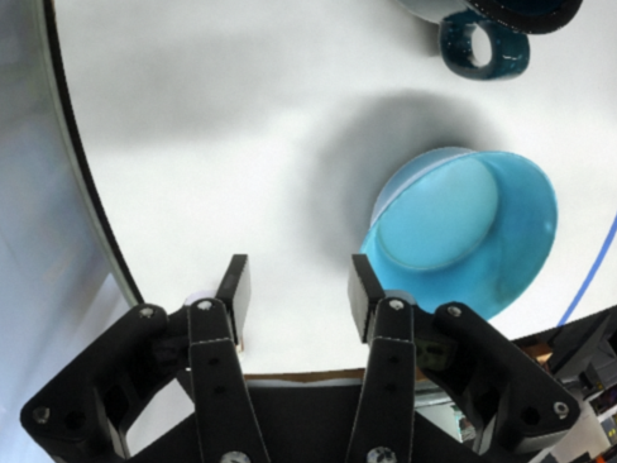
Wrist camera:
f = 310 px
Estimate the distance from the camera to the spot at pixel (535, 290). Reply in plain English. 34.2 cm, roughly.
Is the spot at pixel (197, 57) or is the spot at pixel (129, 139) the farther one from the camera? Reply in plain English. The spot at pixel (129, 139) is more distant.
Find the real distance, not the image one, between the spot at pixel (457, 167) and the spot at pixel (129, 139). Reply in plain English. They're about 26.4 cm apart.
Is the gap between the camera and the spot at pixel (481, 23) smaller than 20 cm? Yep
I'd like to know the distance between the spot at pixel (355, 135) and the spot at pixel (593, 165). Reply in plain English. Estimated: 28.1 cm.
